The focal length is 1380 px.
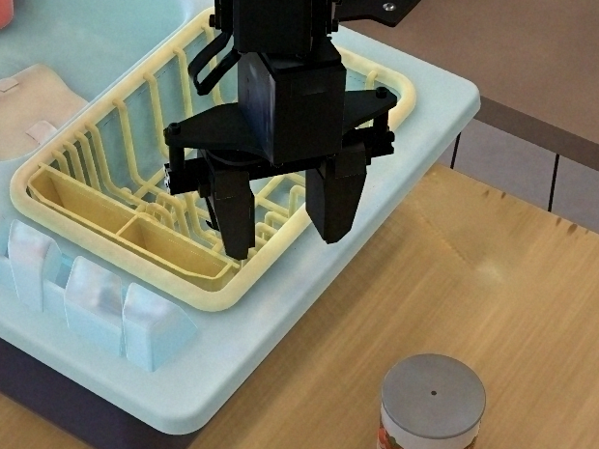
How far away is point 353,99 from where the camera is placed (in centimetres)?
58.0

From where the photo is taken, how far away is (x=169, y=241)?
636 millimetres

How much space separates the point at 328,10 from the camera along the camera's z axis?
19.95 inches

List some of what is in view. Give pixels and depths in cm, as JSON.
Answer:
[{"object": "yellow dish rack", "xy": [193, 281], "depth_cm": 61.5}]

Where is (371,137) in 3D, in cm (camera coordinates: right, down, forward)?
(3.1, -3.7, 58.9)

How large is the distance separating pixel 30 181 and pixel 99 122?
0.058m

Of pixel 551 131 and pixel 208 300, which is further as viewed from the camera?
pixel 551 131

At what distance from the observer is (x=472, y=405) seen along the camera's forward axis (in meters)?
0.603

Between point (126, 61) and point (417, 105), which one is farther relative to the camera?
point (126, 61)

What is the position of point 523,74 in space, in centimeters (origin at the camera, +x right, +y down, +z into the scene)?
(14.6, -9.8, 90.3)

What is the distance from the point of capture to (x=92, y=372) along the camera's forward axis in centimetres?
58.1

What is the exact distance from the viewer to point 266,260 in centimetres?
62.0

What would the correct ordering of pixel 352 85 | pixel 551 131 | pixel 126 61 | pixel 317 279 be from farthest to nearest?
1. pixel 551 131
2. pixel 126 61
3. pixel 352 85
4. pixel 317 279

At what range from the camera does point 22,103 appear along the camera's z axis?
760 mm

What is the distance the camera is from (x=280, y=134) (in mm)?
530

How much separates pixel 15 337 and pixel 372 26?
1.382 ft

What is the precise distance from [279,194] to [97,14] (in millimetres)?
174

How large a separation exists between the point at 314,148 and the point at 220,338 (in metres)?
0.105
